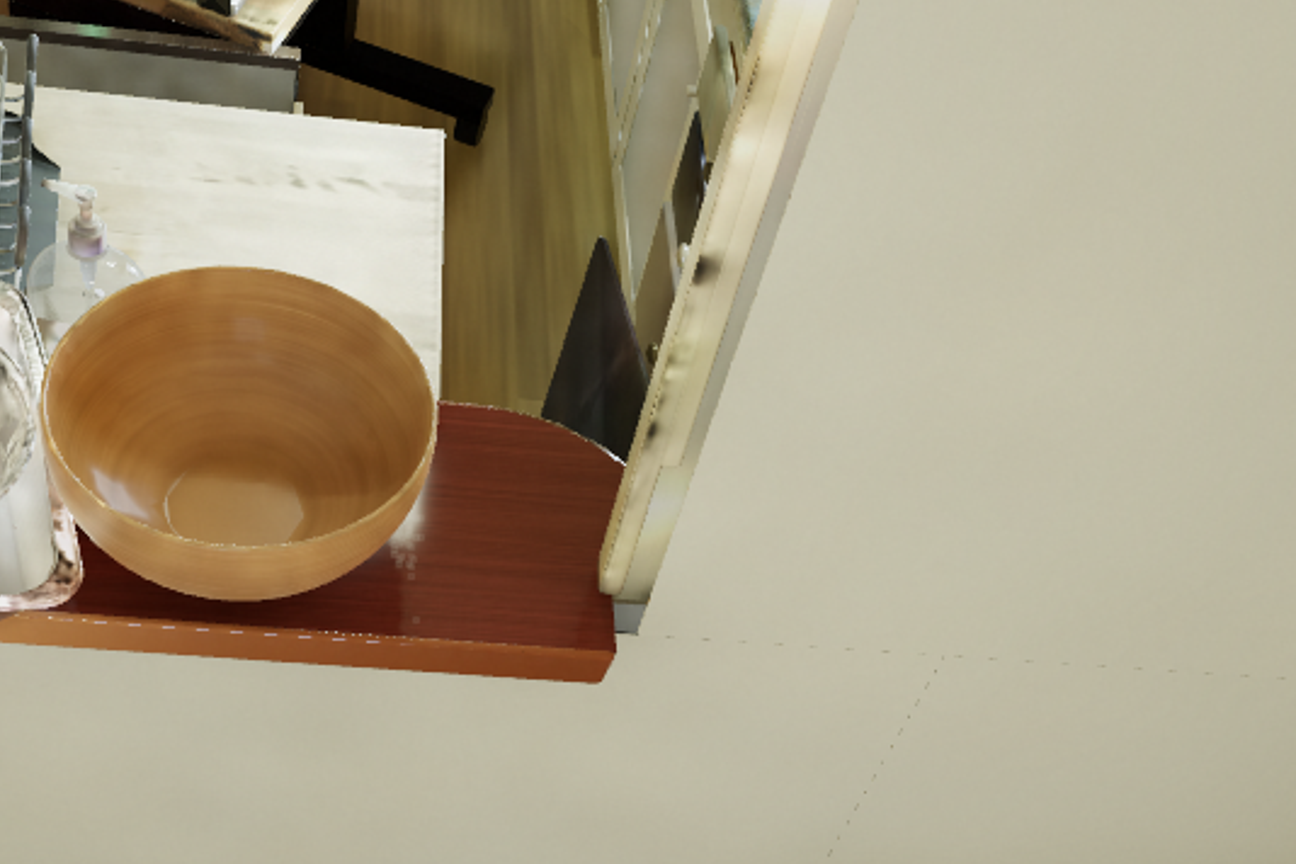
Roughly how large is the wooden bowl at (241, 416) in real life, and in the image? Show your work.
True size ≈ 28.3 cm
Edges: (41, 432), (436, 432)
Size in pixels = 436 - 41 = 395 px
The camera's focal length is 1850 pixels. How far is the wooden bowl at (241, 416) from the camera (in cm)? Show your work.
Depth = focal length · true size / size in pixels = 1850 · 28.3 / 395 = 132.5 cm
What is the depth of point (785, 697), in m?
1.529
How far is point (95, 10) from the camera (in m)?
2.118
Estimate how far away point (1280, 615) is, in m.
1.456
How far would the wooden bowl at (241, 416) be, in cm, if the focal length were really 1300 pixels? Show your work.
Depth = focal length · true size / size in pixels = 1300 · 28.3 / 395 = 93.1 cm
